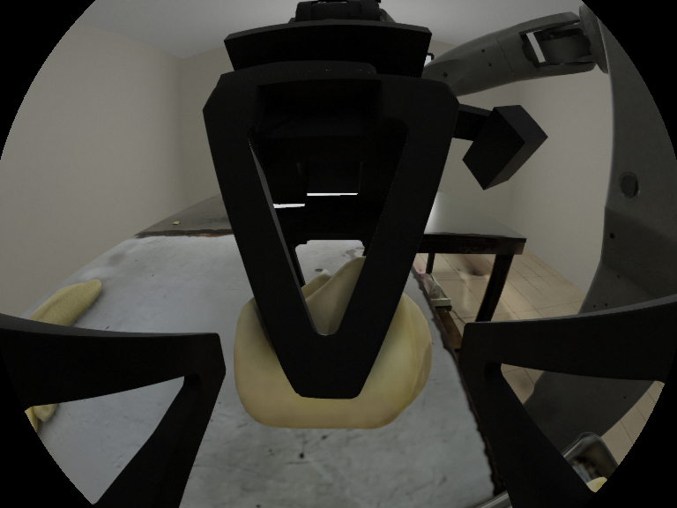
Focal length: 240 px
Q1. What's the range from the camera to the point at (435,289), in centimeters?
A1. Approx. 153.3 cm

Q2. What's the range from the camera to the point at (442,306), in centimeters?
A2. Approx. 141.7 cm

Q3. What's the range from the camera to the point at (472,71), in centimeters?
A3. Approx. 32.4 cm

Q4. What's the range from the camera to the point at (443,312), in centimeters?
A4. Approx. 137.4 cm

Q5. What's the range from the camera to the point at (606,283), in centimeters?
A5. Approx. 18.5 cm

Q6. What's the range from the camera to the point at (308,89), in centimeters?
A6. Approx. 4.9 cm

